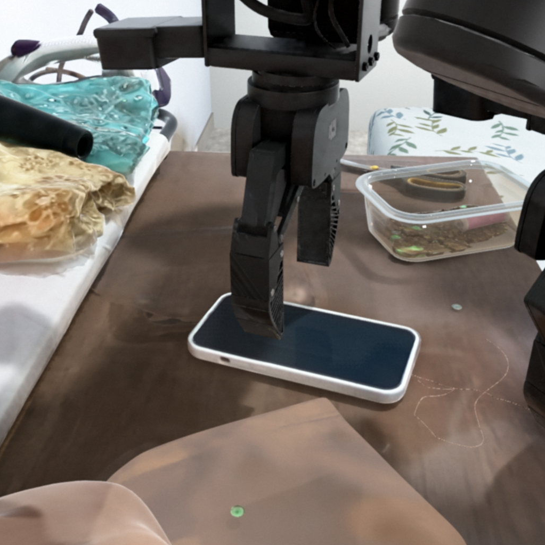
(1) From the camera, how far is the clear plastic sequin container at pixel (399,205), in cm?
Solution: Roughly 70.7 cm.
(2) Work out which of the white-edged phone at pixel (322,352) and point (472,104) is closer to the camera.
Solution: Point (472,104) is closer.
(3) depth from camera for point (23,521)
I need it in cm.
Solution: Roughly 19.1 cm.
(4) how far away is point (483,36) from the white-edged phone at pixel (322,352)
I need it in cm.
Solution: Straight line: 30.5 cm.
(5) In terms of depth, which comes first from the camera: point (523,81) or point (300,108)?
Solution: Point (523,81) is closer.
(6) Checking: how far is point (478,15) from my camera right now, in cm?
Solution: About 23.5 cm from the camera.
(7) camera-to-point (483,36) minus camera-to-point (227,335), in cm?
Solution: Close to -29.0 cm.
